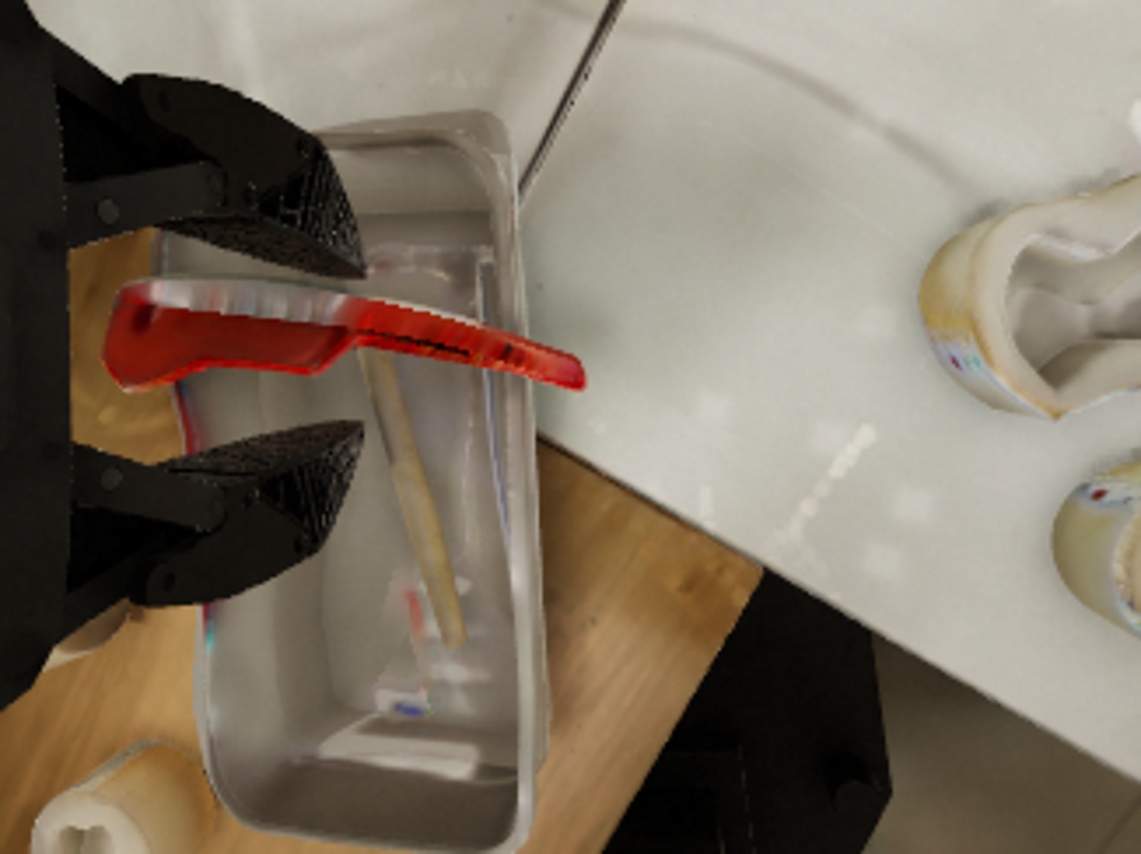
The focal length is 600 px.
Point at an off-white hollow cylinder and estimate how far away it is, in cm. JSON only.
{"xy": [131, 848], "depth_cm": 26.8}
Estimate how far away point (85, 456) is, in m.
0.087
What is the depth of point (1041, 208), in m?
0.189
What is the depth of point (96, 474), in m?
0.089
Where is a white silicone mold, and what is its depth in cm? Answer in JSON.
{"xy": [1062, 299], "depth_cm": 20.6}
